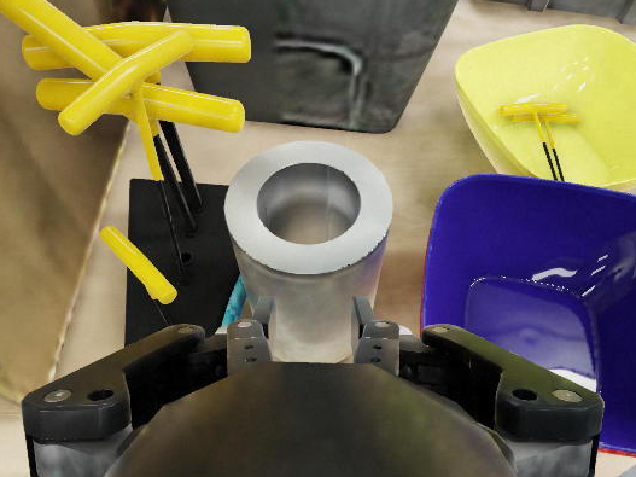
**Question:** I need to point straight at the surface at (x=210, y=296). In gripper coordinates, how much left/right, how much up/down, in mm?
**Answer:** left: 85 millimetres, then down: 41 millimetres

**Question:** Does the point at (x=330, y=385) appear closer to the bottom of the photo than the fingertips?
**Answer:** yes

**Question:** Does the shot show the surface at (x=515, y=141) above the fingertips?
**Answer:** yes

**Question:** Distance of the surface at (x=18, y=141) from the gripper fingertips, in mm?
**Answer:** roughly 270 millimetres

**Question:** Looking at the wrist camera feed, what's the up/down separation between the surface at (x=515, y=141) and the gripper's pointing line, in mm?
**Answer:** up: 87 millimetres

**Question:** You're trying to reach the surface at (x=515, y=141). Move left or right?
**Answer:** right

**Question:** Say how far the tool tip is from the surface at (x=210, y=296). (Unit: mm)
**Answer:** roughly 201 millimetres

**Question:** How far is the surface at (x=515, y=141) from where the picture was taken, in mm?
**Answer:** roughly 516 millimetres

